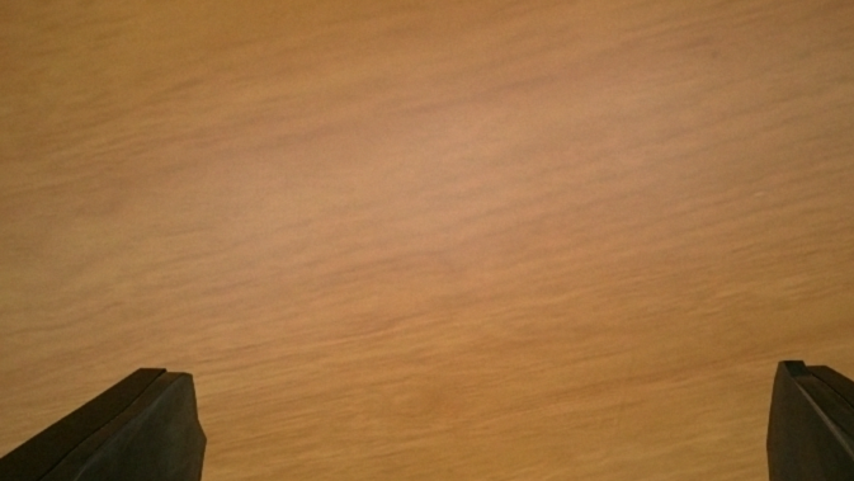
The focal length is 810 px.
**how far sideways is point x=784, y=229 from the tool tip
[cm]**
right 8.6 cm

**Should the hand be moved left or right to match up with point x=397, y=248?**
left

**How far left/right must the TCP travel to sit in line with point x=477, y=373? [cm]**
left 0.2 cm

**how far is point x=784, y=229 in front of gripper along the direction its pointing
[cm]**
12.6 cm

**Along the direction of approach, how far does point x=397, y=248 lie ahead of the tips? [cm]**
12.2 cm

